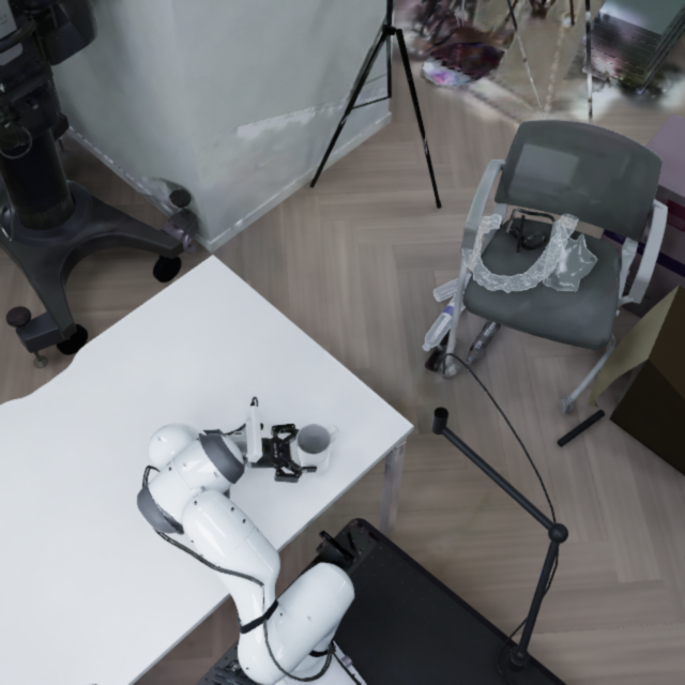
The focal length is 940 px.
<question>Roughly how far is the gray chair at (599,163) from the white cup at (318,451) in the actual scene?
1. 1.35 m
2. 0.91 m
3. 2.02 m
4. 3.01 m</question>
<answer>1</answer>
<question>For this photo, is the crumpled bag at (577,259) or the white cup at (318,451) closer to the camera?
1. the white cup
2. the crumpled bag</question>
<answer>1</answer>
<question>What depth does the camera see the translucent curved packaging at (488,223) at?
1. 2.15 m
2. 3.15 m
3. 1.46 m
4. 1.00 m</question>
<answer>2</answer>
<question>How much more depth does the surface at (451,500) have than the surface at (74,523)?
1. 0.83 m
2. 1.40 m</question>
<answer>1</answer>
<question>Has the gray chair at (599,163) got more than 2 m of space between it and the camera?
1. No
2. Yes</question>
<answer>2</answer>
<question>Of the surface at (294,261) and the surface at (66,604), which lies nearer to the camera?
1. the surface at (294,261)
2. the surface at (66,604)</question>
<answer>2</answer>
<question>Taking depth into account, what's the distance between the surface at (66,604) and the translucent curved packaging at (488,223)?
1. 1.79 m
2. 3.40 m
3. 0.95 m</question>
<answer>1</answer>
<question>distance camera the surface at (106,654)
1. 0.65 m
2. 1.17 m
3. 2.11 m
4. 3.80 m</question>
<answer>3</answer>
